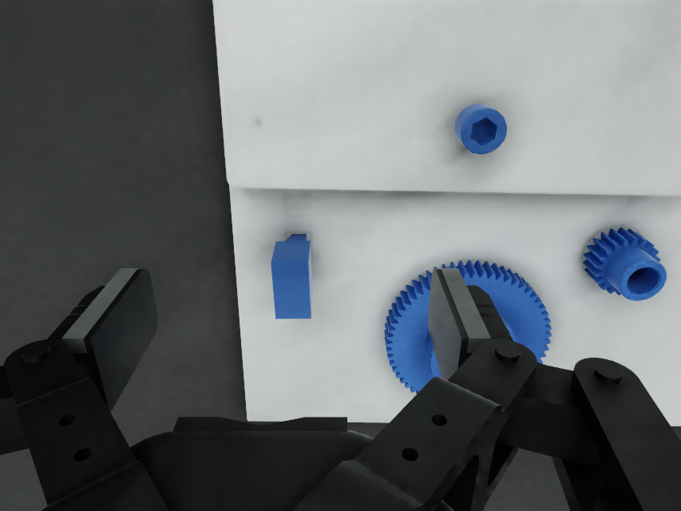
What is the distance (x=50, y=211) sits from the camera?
7.25 inches

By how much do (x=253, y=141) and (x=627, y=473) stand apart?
0.408 feet

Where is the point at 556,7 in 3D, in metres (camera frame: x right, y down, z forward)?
(0.059, -0.068, 0.138)

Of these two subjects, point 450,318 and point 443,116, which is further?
point 443,116

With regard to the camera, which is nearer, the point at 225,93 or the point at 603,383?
the point at 603,383

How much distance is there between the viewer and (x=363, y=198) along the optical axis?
0.18 m

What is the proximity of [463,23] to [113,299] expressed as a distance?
0.393 feet

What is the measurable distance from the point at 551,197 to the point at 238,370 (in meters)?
0.14

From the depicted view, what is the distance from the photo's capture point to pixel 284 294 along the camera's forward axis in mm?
162

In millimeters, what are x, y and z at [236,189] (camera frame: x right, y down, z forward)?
(-36, -23, 174)

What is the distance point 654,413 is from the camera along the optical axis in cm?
9.0

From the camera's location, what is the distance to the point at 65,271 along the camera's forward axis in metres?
0.20

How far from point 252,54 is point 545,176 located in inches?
3.83

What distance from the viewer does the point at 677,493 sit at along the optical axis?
7.5 cm

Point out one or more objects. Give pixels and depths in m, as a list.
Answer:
- blue angular block (286, 291): 0.162 m
- small blue cylinder (485, 130): 0.143 m
- small blue gear (611, 261): 0.175 m

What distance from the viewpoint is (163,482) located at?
0.08m

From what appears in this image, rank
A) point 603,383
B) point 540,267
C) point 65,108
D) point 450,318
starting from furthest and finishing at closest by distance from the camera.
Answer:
point 540,267, point 65,108, point 450,318, point 603,383

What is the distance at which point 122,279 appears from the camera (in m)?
0.14
